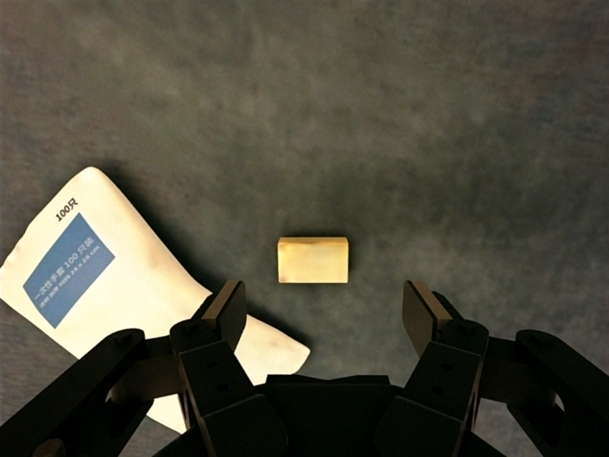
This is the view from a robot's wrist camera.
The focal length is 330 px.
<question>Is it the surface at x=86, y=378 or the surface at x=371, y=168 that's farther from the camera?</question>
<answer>the surface at x=371, y=168</answer>
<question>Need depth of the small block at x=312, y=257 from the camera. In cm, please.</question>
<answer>19.3 centimeters</answer>
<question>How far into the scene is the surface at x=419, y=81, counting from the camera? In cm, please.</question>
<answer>18.5 centimeters</answer>
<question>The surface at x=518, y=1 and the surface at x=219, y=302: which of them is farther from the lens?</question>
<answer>the surface at x=518, y=1</answer>
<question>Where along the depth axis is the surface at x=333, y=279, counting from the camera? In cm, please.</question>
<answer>19.6 centimeters</answer>
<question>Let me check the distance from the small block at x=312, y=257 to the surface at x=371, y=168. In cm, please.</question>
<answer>6.3 centimeters</answer>
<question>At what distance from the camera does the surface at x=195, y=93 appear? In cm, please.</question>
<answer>19.0 centimeters</answer>
